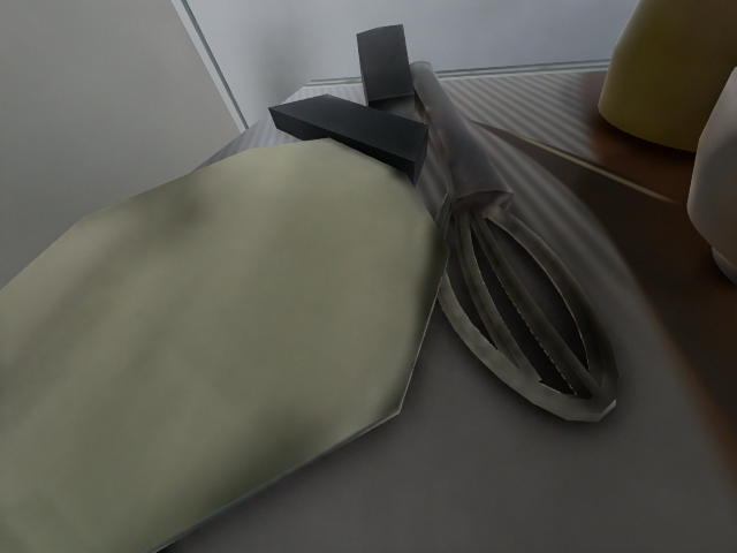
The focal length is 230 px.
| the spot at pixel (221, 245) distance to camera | 0.097 m |
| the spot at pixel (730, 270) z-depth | 0.074 m |
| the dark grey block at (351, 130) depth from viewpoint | 0.140 m |
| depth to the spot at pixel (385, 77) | 0.171 m |
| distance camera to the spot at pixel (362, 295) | 0.074 m |
